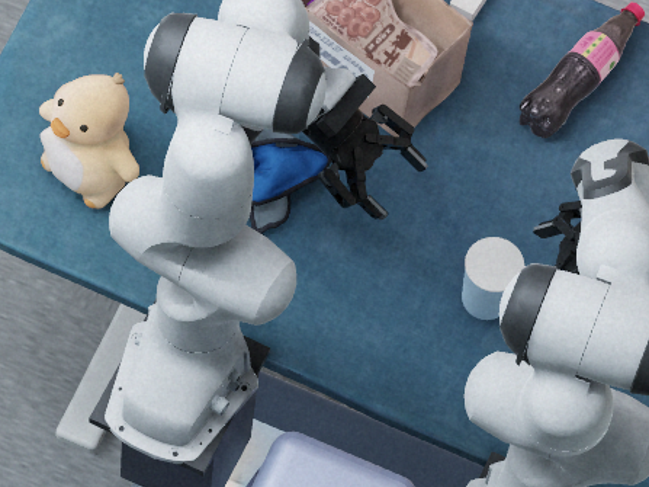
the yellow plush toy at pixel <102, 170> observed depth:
455 cm
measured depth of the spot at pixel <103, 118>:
449 cm
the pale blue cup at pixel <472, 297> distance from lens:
453 cm
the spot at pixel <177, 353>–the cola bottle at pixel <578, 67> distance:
74 cm
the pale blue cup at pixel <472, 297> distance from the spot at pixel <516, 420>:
50 cm
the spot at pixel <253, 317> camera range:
417 cm
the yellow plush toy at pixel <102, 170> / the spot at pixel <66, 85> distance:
13 cm
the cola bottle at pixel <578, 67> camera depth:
469 cm
